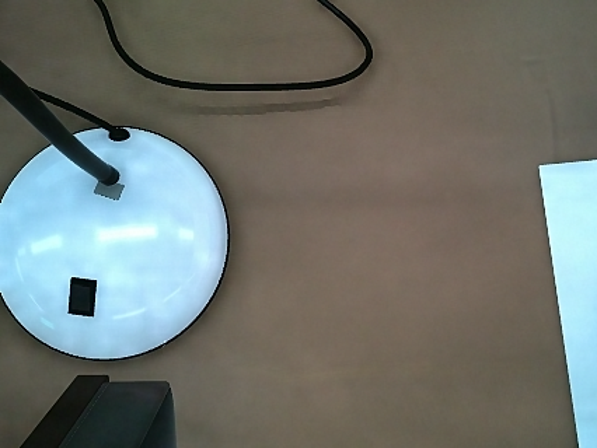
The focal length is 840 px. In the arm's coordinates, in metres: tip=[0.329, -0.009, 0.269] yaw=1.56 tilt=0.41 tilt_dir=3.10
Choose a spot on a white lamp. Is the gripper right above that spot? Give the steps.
White lamp: pixel (98, 251)
Spot straight below the gripper: (361, 383)
Error right in the image ≈ -0.147 m
Error up in the image ≈ 0.073 m
Image right, in the arm's axes = (cos(yaw), sin(yaw)) = (cos(1.56), sin(1.56)) = (0.011, 1.000)
Image up, in the arm's axes = (-sin(yaw), cos(yaw)) = (-1.000, 0.011)
Move = error right × image right + error up × image up = -0.147 × (0.011, 1.000) + 0.073 × (-1.000, 0.011) = (-0.075, -0.146) m
Goal = tip + move = (0.329, -0.009) + (-0.075, -0.146) = (0.254, -0.155) m
Length of the move = √((-0.075)² + (-0.146)²) = 0.164 m
Lined up (within 0.02 m)? 0.164 ≥ 0.02, so no
